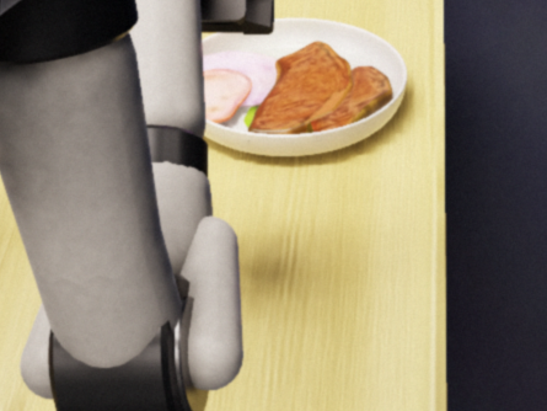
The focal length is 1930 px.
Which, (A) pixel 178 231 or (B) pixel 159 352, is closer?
(B) pixel 159 352

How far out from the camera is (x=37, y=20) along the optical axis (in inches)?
34.07

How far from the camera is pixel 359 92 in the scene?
1.660 metres

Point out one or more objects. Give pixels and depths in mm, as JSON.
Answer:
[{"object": "steak", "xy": [322, 81], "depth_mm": 1676}]

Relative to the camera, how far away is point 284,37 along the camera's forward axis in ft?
5.765

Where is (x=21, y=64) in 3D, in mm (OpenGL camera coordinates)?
(-114, 64, -876)

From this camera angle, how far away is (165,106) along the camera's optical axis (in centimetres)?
106.1

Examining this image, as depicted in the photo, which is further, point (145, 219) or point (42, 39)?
point (145, 219)

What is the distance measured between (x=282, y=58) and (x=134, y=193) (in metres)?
0.803

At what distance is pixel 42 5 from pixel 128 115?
75 mm

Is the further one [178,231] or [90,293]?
[178,231]

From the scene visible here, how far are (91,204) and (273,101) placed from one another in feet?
2.486

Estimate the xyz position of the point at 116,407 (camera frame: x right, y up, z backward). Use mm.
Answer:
(-79, -102, -975)

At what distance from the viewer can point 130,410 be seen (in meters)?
0.974

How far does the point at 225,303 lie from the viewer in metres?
1.011

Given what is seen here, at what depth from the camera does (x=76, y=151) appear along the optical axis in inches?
35.40

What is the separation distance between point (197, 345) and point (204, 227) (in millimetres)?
83

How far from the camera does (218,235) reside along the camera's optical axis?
104.4 cm
